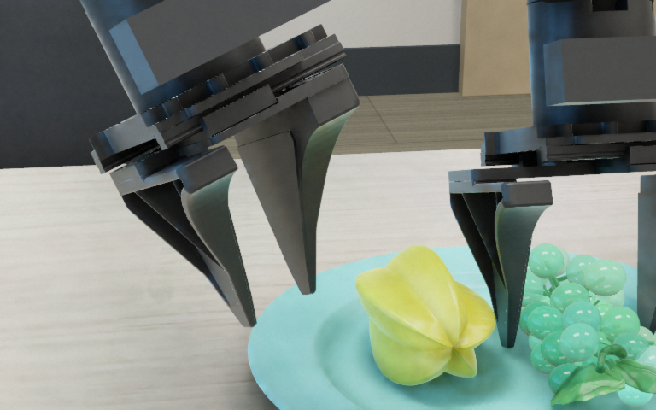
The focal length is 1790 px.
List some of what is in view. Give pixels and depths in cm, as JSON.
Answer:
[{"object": "yellow starfruit", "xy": [417, 329], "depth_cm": 78.2}]

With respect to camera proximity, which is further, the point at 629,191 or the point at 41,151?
the point at 41,151

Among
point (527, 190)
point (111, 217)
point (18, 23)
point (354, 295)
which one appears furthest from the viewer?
point (18, 23)

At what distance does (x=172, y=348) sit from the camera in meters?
0.86

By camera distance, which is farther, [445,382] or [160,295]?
[160,295]

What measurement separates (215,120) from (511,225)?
0.17 m

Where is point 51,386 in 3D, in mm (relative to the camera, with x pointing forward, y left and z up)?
(823, 127, -83)

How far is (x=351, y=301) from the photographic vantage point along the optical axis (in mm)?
888

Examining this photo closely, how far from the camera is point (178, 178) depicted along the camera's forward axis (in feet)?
2.16

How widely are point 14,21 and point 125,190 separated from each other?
435mm

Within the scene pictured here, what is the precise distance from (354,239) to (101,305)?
0.16 meters

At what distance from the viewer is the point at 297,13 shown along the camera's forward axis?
623 mm

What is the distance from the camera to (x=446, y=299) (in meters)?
0.79

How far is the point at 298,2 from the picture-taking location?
0.62 m

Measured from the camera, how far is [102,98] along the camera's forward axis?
1.17 m

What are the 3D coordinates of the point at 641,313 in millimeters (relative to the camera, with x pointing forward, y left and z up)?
(857, -150, -52)

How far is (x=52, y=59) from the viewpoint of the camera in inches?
45.28

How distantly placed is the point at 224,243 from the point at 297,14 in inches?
4.91
